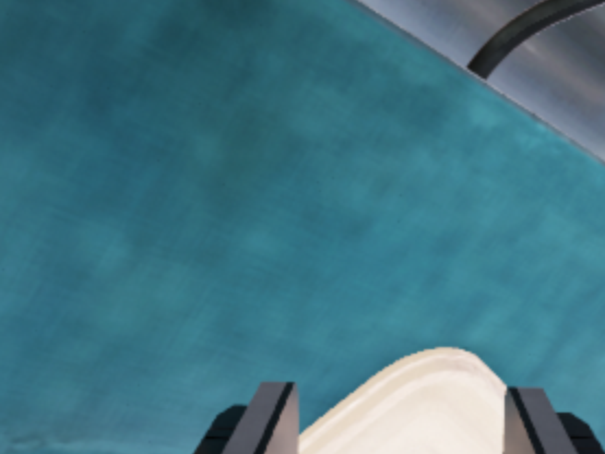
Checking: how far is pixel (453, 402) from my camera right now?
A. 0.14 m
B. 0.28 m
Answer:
B. 0.28 m
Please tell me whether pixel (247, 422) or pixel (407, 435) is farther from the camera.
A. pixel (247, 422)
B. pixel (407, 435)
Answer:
B. pixel (407, 435)
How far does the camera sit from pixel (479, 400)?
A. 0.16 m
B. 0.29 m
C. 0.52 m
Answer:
B. 0.29 m
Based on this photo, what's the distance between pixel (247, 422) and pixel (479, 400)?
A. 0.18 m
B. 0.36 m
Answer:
A. 0.18 m
